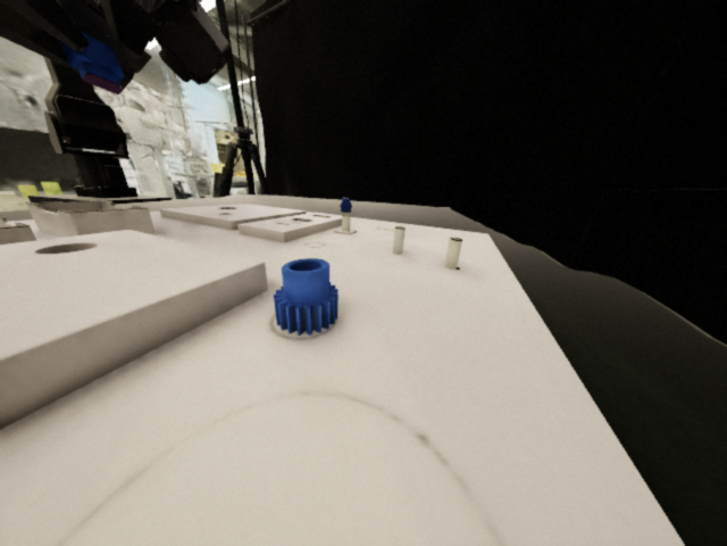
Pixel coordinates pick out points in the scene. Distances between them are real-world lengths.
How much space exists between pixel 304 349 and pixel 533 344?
0.247 feet

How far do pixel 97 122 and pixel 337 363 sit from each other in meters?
0.63

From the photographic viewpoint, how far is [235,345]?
2.55 inches

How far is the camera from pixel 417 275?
0.407 feet

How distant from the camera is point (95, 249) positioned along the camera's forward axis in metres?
0.09

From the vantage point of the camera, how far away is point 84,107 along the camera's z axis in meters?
0.36

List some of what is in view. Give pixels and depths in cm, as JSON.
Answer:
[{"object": "small blue gear", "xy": [297, 297], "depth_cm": 6.9}, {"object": "light stand", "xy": [242, 141], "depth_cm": 71.8}]

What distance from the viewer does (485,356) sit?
0.07m

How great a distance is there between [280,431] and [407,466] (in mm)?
25

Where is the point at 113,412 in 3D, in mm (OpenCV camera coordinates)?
(-52, 29, 45)

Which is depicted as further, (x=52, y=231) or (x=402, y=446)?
(x=52, y=231)

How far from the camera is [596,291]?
0.12 meters

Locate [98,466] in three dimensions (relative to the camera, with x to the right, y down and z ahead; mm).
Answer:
(-45, 33, 37)

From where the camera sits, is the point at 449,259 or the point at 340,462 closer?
the point at 340,462

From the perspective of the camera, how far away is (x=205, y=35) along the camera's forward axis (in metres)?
0.22

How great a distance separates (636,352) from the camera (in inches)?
3.15

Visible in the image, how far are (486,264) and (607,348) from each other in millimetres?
78

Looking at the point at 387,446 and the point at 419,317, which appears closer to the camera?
the point at 387,446
